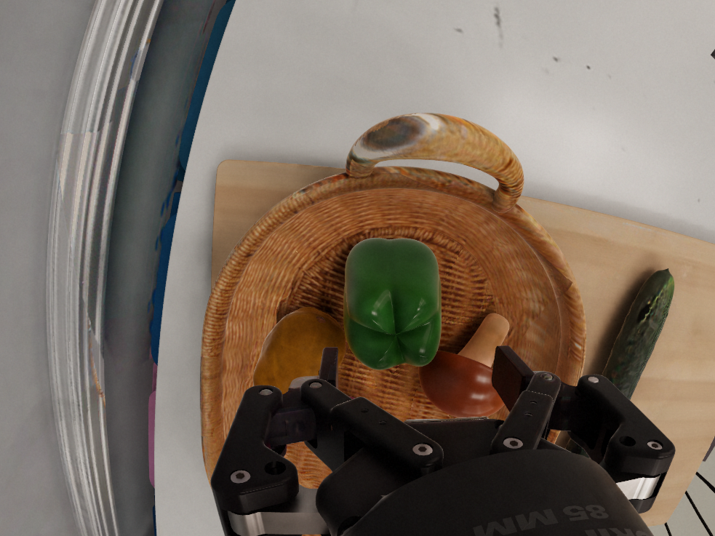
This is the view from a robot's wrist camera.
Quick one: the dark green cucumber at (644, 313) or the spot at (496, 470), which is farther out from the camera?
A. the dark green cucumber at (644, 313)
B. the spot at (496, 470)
A
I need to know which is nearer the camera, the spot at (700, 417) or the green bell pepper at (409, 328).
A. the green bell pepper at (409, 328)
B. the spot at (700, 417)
A
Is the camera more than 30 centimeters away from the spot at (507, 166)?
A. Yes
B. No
B
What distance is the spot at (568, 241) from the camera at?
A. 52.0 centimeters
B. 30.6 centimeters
B
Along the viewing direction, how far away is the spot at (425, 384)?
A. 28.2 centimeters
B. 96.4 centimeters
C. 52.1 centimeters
A
